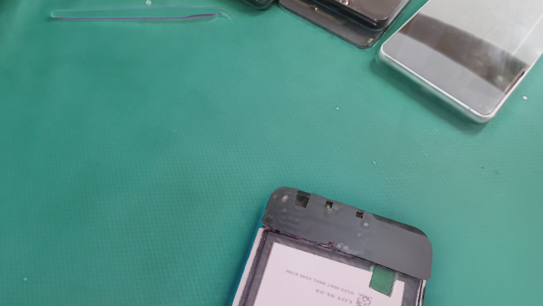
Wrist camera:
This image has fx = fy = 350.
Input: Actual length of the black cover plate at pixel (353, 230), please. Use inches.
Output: 2.9 in.
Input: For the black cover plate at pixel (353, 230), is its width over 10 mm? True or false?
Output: True.
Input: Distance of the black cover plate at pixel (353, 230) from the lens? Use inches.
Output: 6.0 in.
